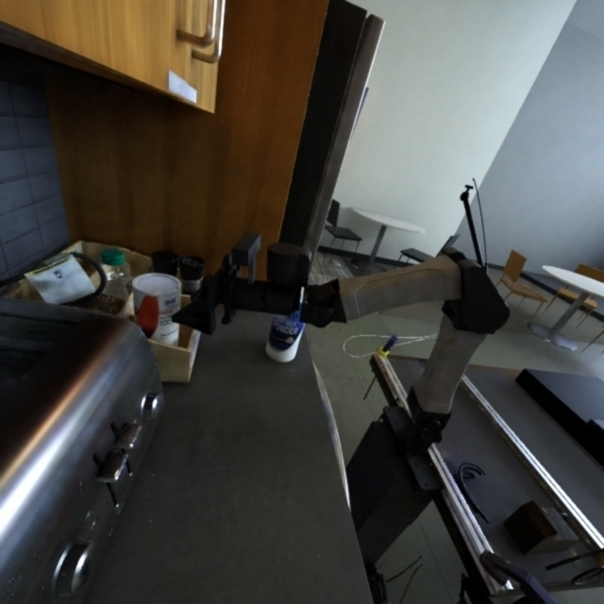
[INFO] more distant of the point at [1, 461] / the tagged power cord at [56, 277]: the tagged power cord at [56, 277]
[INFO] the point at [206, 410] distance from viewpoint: 20 inches
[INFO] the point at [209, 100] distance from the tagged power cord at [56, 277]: 15 inches
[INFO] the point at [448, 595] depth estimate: 42 inches
